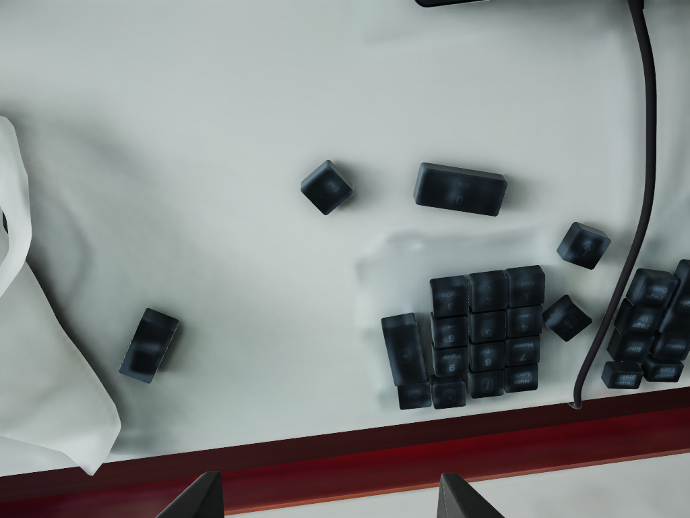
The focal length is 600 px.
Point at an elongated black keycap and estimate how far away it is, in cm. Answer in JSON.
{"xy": [142, 358], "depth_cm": 27.8}
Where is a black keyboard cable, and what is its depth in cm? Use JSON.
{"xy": [649, 78], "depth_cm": 21.9}
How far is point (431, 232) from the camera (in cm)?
26.1
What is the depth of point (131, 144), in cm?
24.0
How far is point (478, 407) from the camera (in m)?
0.31
